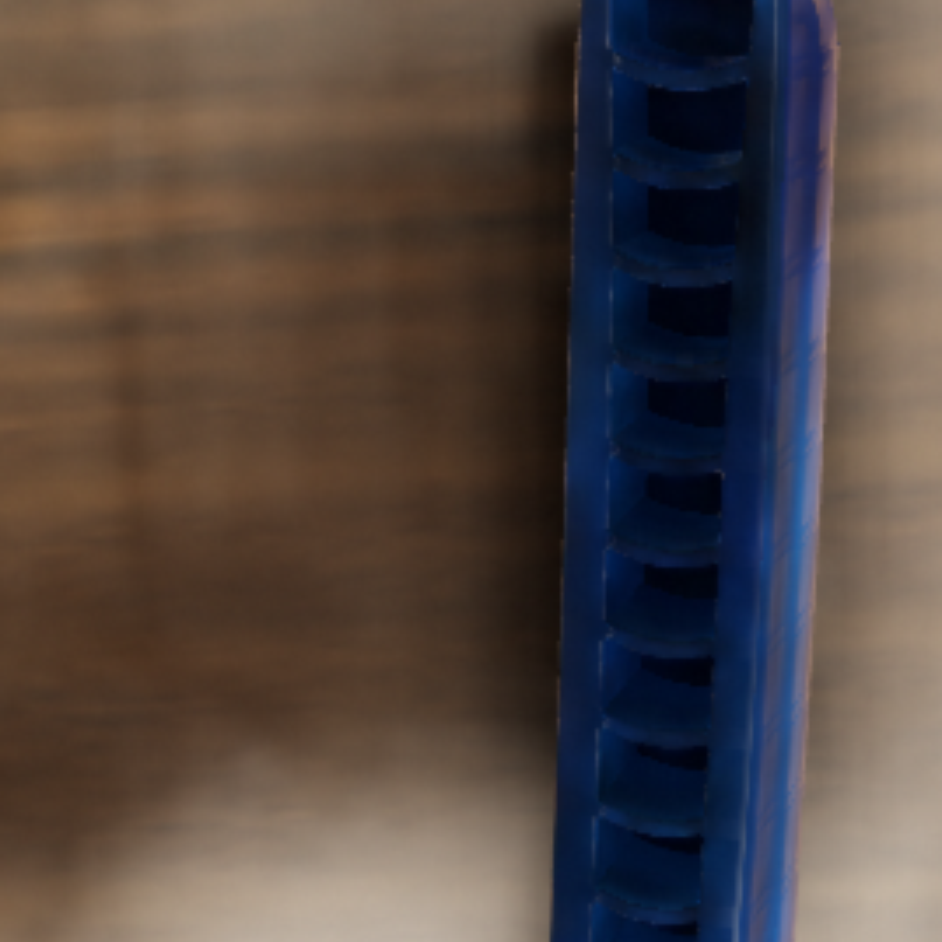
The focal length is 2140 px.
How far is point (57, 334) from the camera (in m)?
0.109
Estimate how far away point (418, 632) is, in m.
0.110
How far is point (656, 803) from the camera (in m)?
0.102
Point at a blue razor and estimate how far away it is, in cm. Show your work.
Pixel: (660, 905)
Edge pixels: (564, 478), (818, 488)
Apparent span = √((818 - 564)² + (488 - 478)²) = 254 px
True span ≈ 1.2 cm
Distance from the camera = focal length · true span / apparent span = 2140 · 1.2 / 254 = 10.1 cm
